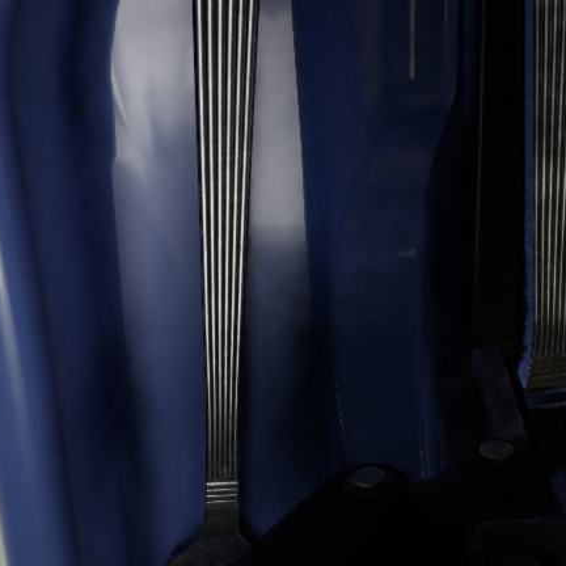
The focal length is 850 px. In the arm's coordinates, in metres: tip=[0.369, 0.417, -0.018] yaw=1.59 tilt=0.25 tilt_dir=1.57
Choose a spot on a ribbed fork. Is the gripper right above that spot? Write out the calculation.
Ribbed fork: pixel (222, 281)
Where the gripper would land: (499, 341)
Gap right in the picture ≈ -0.060 m
Gap up in the picture ≈ 0.020 m
Picture right, in the arm's axes = (cos(yaw), sin(yaw)) = (cos(1.59), sin(1.59)) = (-0.019, 1.000)
Picture up, in the arm's axes = (-sin(yaw), cos(yaw)) = (-1.000, -0.019)
Move = gap right * picture right + gap up * picture up = -0.060 * (-0.019, 1.000) + 0.020 * (-1.000, -0.019) = (-0.019, -0.060) m
Target = tip + move = (0.369, 0.417) + (-0.019, -0.060) = (0.350, 0.357) m
Length of the move = sqrt((-0.019)^2 + (-0.060)^2) = 0.063 m
Lined up (within 0.02 m)? 0.063 >= 0.02, so no
